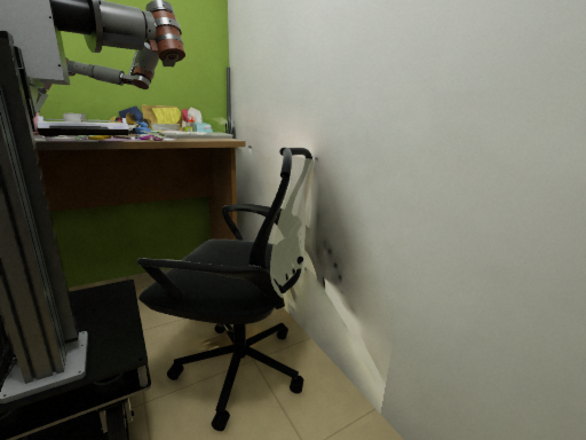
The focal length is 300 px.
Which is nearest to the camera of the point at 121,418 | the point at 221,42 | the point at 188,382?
the point at 121,418

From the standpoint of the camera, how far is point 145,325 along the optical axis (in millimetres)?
1574

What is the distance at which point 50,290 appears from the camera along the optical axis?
2.567ft

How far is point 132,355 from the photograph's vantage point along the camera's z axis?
873 millimetres

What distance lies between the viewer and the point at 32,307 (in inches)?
28.10

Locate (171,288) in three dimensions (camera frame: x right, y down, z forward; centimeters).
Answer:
(-38.9, 21.7, 96.3)

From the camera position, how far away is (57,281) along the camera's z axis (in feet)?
2.605

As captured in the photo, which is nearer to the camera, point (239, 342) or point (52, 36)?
point (52, 36)

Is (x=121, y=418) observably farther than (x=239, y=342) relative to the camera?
No

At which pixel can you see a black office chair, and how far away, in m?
(219, 281), 1.081 m

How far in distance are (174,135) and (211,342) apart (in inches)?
40.90

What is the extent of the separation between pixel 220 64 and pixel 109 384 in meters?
1.832

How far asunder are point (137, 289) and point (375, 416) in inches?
60.05

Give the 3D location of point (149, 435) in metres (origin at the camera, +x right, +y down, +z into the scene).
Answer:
(-0.494, 0.742, 1.039)

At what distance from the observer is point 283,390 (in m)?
1.233

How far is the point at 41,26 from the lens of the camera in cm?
72.4

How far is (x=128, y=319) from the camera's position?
1.027m

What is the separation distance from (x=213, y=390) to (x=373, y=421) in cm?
63.2
